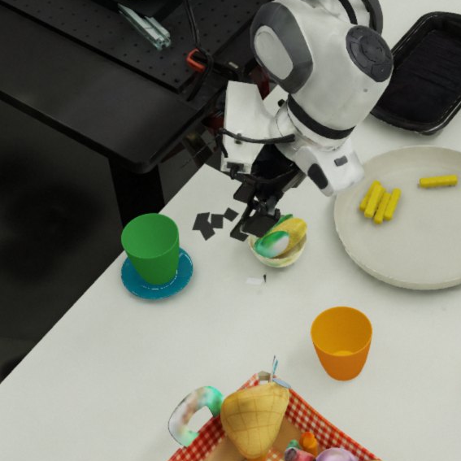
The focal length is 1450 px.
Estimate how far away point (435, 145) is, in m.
2.082
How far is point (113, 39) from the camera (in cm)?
224.0
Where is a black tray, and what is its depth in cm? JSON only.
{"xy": [457, 45], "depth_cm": 225.7}
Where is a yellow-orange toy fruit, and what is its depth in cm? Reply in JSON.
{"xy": [262, 410], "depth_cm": 168.7}
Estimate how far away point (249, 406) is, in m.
1.684
